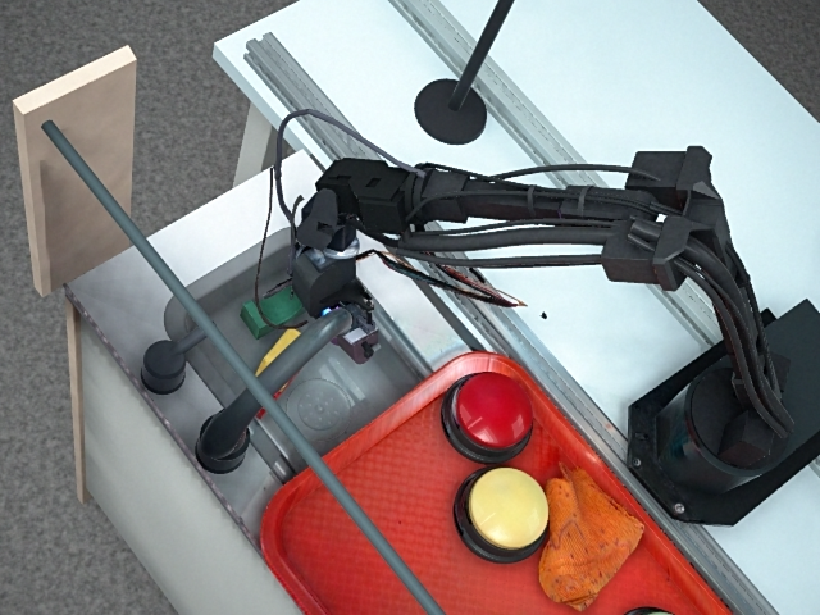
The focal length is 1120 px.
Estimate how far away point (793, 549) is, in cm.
107.4
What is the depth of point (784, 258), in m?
1.22
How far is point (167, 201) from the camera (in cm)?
188.2
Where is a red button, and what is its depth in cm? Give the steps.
Location: (488, 423)
Edges: (486, 371), (486, 465)
Apparent span = 465 − 371 = 94 px
Actual span ≈ 8.4 cm
Distance = focal length × actual span / apparent span = 1120 × 8.4 / 94 = 100.1 cm
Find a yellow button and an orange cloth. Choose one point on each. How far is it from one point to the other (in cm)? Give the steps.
Yellow button: at (491, 516), depth ≈ 95.8 cm
Orange cloth: at (588, 514), depth ≈ 101.0 cm
Gap across the image ≈ 9.2 cm
Depth gap = 101.0 − 95.8 = 5.2 cm
Total distance = √(gap across the image² + depth gap²) = √(9.2² + 5.2²) = 10.6 cm
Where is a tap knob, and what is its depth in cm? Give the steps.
Location: (168, 379)
Edges: (148, 346), (185, 364)
Apparent span = √((185 − 148)² + (364 − 346)²) = 41 px
Actual span ≈ 3.5 cm
Distance = focal length × actual span / apparent span = 1120 × 3.5 / 41 = 95.6 cm
